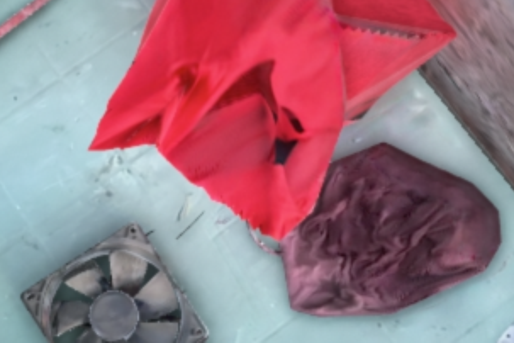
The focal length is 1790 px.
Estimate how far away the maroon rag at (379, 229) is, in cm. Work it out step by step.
Real span ~ 18.7 cm
Opposite edges: (285, 274), (474, 185)
Span in pixels = sqrt((474 - 285)**2 + (274 - 185)**2) = 209 px
Distance from the camera = focal length * real span / span in pixels = 1790 * 18.7 / 209 = 160.2 cm
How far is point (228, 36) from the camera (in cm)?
140.9
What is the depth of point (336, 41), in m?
1.384
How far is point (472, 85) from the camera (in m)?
1.604
